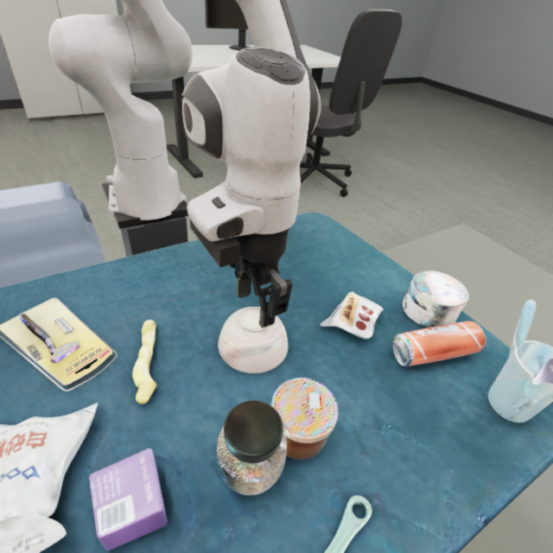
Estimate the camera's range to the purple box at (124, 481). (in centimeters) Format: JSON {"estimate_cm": 40.6}
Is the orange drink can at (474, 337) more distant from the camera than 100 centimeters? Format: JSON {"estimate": false}
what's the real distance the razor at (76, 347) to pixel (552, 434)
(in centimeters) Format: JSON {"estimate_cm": 72.4}
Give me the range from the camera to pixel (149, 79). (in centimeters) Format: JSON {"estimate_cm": 73.5}
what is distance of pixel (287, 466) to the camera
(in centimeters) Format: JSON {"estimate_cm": 47.9}
